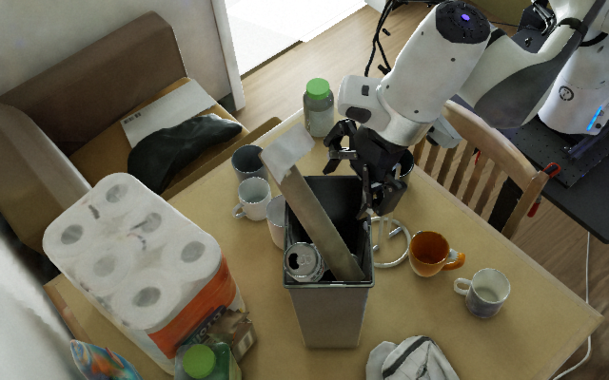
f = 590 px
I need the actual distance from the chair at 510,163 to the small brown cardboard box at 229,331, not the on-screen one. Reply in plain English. About 0.76 m, straight-line.
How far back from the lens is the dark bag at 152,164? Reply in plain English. I'd say 1.84 m.
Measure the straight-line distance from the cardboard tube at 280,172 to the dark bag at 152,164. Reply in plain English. I'd say 0.95 m.
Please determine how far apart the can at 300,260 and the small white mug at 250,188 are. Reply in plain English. The distance is about 0.56 m.
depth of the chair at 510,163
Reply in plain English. 1.39 m, roughly.
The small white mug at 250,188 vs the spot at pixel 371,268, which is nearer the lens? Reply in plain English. The spot at pixel 371,268 is nearer.
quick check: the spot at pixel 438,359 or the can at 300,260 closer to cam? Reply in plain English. The can at 300,260 is closer to the camera.
